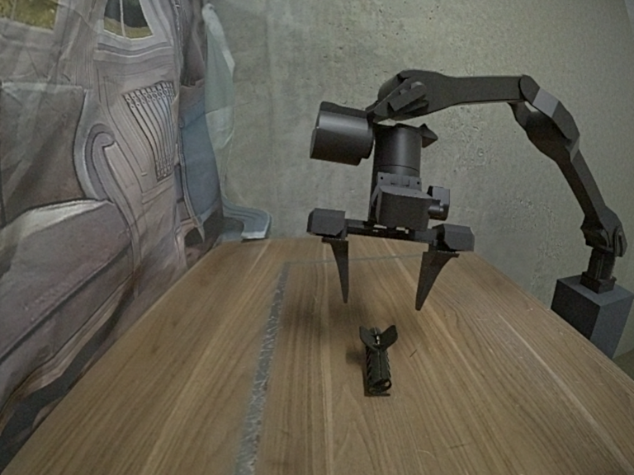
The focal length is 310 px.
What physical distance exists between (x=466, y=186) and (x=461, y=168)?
0.063 meters

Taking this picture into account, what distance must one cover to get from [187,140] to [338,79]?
46.5 cm

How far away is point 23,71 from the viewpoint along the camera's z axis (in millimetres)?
184

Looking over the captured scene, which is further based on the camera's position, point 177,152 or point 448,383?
point 177,152

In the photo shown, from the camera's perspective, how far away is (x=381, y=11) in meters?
0.766

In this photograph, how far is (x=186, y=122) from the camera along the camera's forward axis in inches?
28.62

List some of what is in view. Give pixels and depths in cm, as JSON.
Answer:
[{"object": "black hair clip", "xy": [381, 340], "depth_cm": 34.5}]

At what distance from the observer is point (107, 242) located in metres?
0.366

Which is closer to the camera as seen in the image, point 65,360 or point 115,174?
point 65,360

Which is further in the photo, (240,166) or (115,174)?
(240,166)

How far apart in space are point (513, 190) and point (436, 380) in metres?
0.871

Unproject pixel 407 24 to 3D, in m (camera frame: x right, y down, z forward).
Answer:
(0.280, -0.662, 0.775)

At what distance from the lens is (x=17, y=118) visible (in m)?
0.197

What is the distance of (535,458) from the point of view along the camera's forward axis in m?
0.181

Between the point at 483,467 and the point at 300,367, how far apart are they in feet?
0.797

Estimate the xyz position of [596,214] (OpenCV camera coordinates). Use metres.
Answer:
(0.495, -0.040, 0.391)

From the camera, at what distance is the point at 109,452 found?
0.209 m

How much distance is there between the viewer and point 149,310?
0.516m
